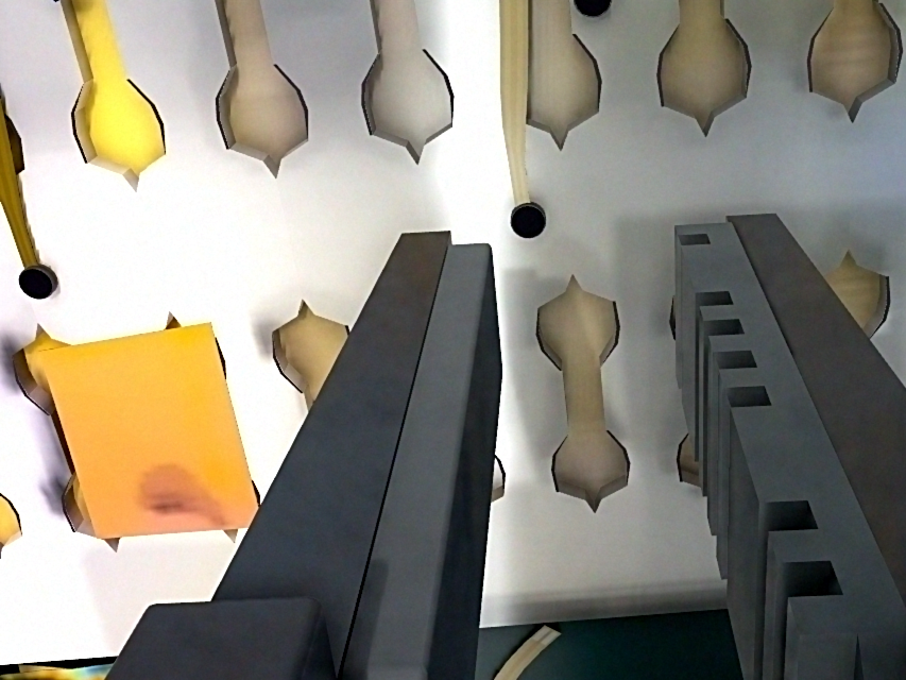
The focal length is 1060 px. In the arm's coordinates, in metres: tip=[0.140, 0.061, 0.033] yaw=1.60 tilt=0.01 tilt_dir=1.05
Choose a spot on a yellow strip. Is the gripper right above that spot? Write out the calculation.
Yellow strip: at (36, 277)
Going straight down, the gripper lands at: (577, 161)
Offset right in the image ≈ -0.059 m
Offset up in the image ≈ -0.008 m
Image right, in the arm's axes = (cos(yaw), sin(yaw)) = (cos(1.60), sin(1.60)) = (-0.029, 1.000)
Image up, in the arm's axes = (-sin(yaw), cos(yaw)) = (-1.000, -0.029)
Move = offset right × image right + offset up × image up = -0.059 × (-0.029, 1.000) + (-0.008) × (-1.000, -0.029) = (0.010, -0.059) m
New position = tip + move = (0.140, 0.061) + (0.010, -0.059) = (0.150, 0.002) m
Length of the move = √(0.010² + (-0.059)²) = 0.060 m
Lined up (within 0.02 m)? 0.060 ≥ 0.02, so no
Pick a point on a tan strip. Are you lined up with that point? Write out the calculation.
Tan strip: at (533, 647)
Going straight down, the gripper lands at: (577, 161)
Offset right in the image ≈ -0.010 m
Offset up in the image ≈ -0.072 m
Image right, in the arm's axes = (cos(yaw), sin(yaw)) = (cos(1.60), sin(1.60)) = (-0.029, 1.000)
Image up, in the arm's axes = (-sin(yaw), cos(yaw)) = (-1.000, -0.029)
Move = offset right × image right + offset up × image up = -0.010 × (-0.029, 1.000) + (-0.072) × (-1.000, -0.029) = (0.072, -0.008) m
New position = tip + move = (0.140, 0.061) + (0.072, -0.008) = (0.212, 0.053) m
Length of the move = √(0.072² + (-0.008)²) = 0.072 m
Lined up (within 0.02 m)? 0.072 ≥ 0.02, so no
